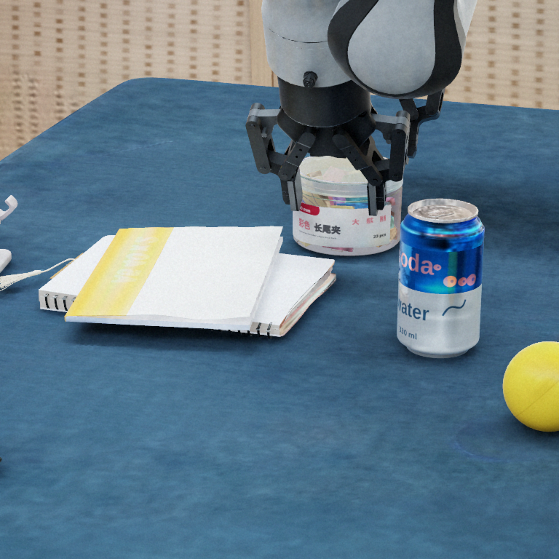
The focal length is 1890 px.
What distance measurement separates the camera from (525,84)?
2612 mm

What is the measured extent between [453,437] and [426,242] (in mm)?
171

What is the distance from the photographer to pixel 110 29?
273.5 cm

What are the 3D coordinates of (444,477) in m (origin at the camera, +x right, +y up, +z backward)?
(0.111, -0.133, -1.276)

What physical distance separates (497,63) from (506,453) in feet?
4.51

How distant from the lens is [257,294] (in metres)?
1.52

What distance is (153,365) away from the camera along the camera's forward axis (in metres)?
1.46

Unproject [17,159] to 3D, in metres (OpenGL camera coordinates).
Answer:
(-0.273, 0.125, -1.979)

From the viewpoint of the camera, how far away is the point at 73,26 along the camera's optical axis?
274.5 cm

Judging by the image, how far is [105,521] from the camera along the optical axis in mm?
1210

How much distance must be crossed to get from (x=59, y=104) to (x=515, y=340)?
1410 mm

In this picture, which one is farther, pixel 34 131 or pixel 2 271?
pixel 34 131

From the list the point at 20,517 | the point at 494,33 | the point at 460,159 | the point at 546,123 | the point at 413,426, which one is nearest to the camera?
the point at 20,517

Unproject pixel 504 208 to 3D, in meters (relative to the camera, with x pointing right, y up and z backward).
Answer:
(0.218, 0.069, -1.836)

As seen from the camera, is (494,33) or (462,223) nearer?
(462,223)

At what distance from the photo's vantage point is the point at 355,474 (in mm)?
1279

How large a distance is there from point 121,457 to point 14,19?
1569mm

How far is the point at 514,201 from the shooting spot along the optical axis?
6.089ft

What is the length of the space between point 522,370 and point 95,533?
328mm

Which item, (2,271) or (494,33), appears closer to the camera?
(2,271)

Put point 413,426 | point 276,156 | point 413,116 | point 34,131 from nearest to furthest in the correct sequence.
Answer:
point 413,426
point 276,156
point 413,116
point 34,131

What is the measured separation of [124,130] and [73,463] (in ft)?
2.79

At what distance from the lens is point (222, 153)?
2006mm
